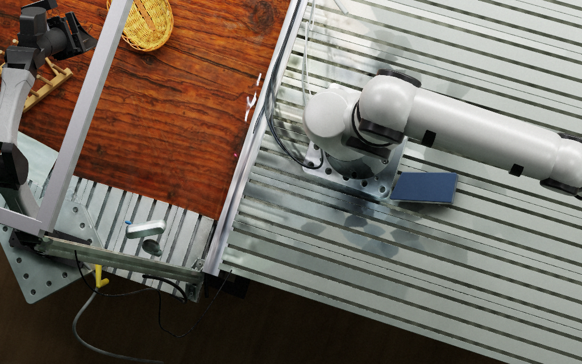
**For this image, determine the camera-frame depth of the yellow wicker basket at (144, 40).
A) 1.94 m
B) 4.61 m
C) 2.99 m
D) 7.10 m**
B)

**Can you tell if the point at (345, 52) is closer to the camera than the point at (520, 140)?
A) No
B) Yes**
A)

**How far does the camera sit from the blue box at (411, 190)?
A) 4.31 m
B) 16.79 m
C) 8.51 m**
A)

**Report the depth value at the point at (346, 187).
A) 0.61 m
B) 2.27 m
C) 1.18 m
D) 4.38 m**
D)

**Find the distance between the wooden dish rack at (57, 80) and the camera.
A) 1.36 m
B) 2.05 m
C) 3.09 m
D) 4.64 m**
D)

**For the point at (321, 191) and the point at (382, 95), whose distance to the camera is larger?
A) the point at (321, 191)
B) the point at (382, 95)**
A)

